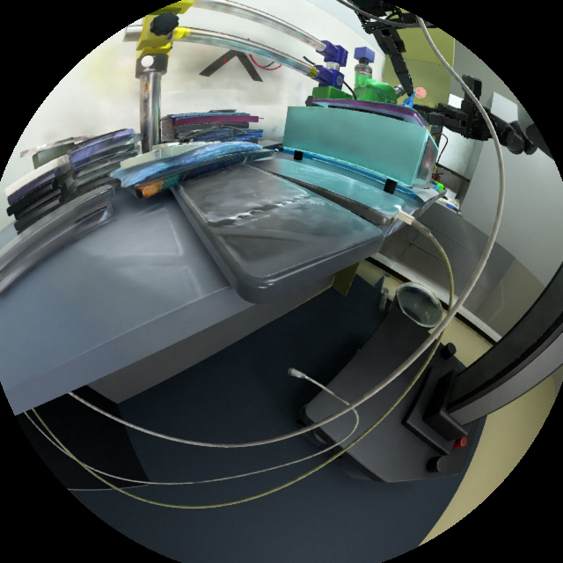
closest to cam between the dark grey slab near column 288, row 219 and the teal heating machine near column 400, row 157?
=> the dark grey slab
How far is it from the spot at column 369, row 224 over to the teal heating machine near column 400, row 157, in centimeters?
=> around 15.1 centimetres
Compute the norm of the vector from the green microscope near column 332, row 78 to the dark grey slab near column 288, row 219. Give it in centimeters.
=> around 46.8 centimetres
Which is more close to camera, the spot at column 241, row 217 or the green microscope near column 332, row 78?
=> the spot at column 241, row 217
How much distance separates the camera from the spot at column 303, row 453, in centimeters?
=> around 56.4 centimetres
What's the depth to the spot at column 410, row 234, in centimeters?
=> around 114.1 centimetres
